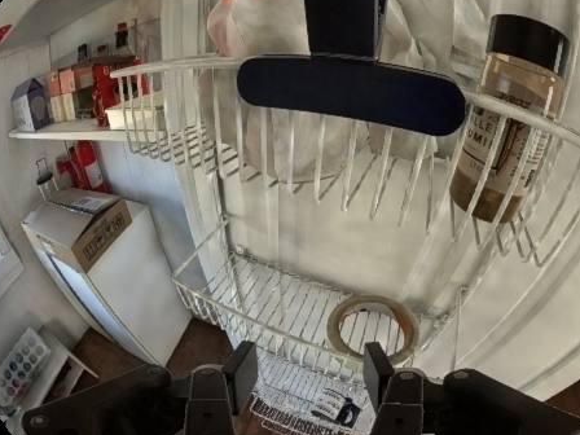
[request] what in-plane offset gets the end effector aligned with the point at (x=462, y=284) in the wrist cam view
In millimeters, please. Number only. Count right and down as positive.
[reply] (+162, -11)
[request] fingertips to the point at (x=473, y=303) under 600 millimetres? (Y/N)
[reply] Y
[request] How far ahead along the tool axis is the point at (x=462, y=284) from the TCP, in millimeters? Number only.
[reply] 134
